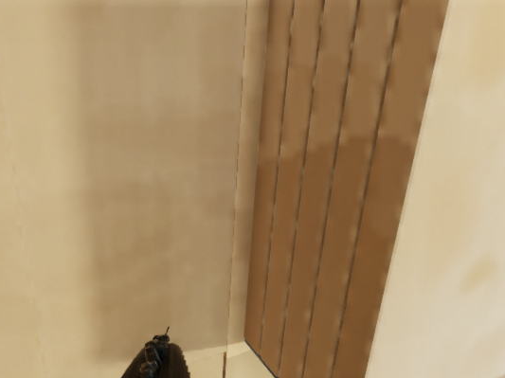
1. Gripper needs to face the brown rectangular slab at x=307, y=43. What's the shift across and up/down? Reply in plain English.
You'd go 1.1 in right and 2.1 in up.
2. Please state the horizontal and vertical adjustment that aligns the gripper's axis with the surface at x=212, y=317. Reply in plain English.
To line the gripper up with the surface at x=212, y=317 in its own frame, it should move 0.4 in right and 1.0 in down.
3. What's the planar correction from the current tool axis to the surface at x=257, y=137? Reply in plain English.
Aligning the claw with the surface at x=257, y=137 in the tool frame takes 0.8 in right and 1.1 in up.
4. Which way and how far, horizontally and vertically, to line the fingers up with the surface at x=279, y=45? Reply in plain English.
1.0 in right and 2.0 in up, then it's aligned.
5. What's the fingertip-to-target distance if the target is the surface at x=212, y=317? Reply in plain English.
Approximately 2.1 in.
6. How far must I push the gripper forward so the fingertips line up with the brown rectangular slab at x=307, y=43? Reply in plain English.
It's 1.4 in.
